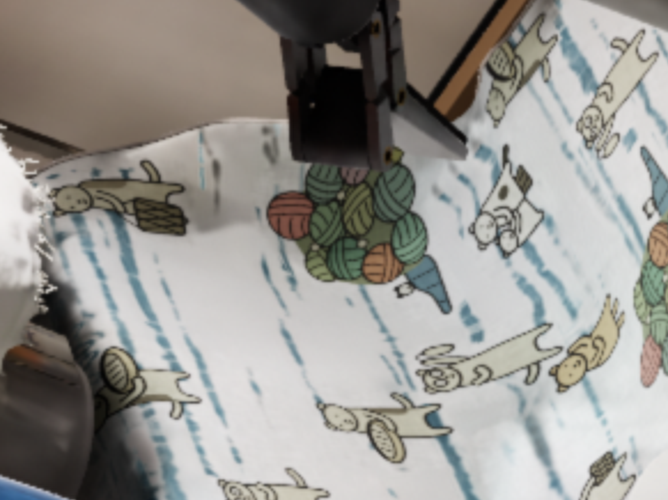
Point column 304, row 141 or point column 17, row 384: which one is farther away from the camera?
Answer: point column 17, row 384
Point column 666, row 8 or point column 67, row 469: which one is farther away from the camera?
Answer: point column 67, row 469
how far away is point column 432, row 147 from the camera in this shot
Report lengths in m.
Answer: 1.52
